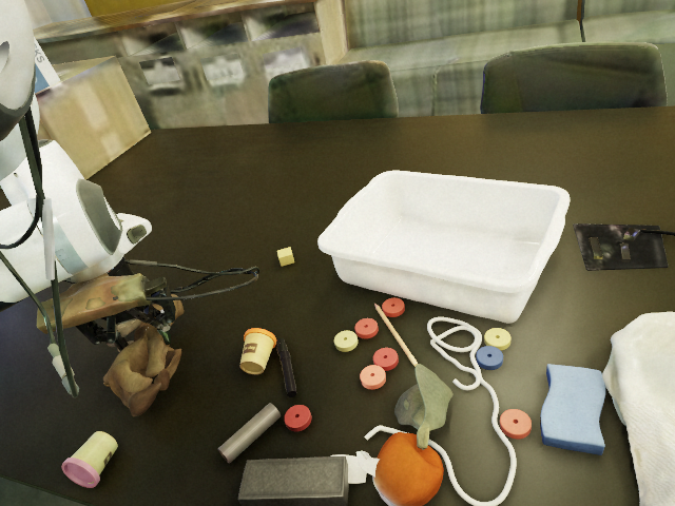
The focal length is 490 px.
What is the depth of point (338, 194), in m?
1.169
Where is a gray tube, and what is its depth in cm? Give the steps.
Position in the image: (247, 438)
Endpoints: (222, 456), (276, 409)
Apparent span = sqrt((276 - 222)^2 + (456 - 409)^2) = 72 px
Real span: about 9.1 cm
Depth = focal length * real span / apparent span = 490 * 9.1 / 72 = 61.9 cm
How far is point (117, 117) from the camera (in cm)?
166.1
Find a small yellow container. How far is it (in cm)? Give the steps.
Position in the image: (100, 450)
Endpoints: (87, 462), (107, 433)
Apparent span = sqrt((107 - 87)^2 + (462 - 433)^2) = 35 px
Real span: about 4.5 cm
Depth = focal length * real span / apparent span = 490 * 4.5 / 35 = 63.0 cm
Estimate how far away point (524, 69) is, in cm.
131.4
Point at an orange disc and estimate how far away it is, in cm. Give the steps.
Position in the image: (375, 372)
Endpoints: (360, 380), (385, 374)
Apparent span = sqrt((385 - 360)^2 + (380 - 374)^2) = 26 px
Real span: about 3.6 cm
Depth = focal length * real span / apparent span = 490 * 3.6 / 26 = 67.8 cm
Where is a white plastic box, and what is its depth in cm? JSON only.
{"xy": [378, 232], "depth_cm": 98.1}
